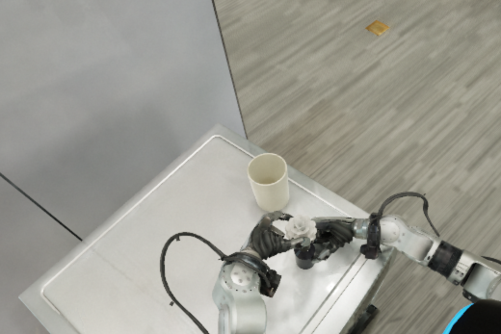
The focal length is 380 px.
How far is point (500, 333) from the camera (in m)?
0.246
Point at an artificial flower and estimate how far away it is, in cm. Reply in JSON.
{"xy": [297, 224], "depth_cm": 65.3}
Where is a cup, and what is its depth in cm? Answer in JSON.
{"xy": [268, 176], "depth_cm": 87.0}
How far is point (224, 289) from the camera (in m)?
0.507
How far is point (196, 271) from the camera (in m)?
0.795
